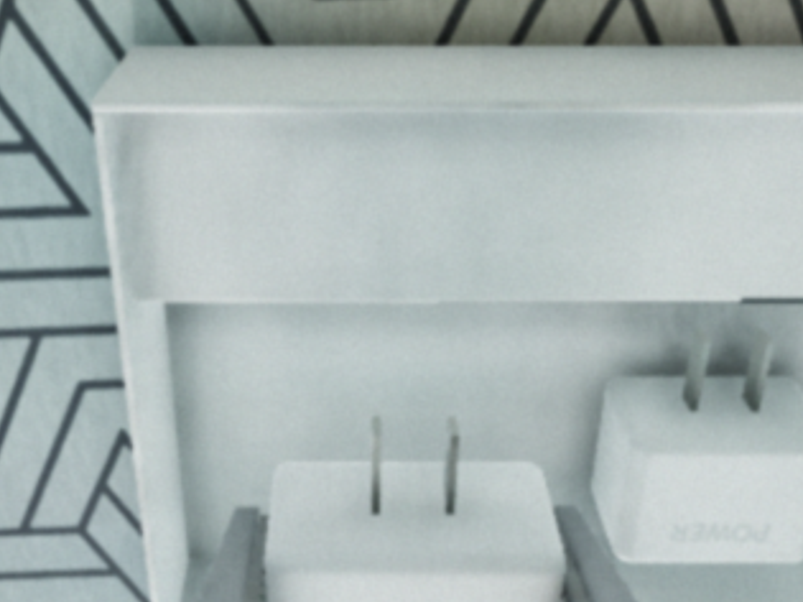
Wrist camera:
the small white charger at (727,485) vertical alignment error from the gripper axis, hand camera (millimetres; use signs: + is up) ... +9
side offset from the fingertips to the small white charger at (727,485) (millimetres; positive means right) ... +66
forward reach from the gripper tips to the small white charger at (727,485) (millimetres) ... 15
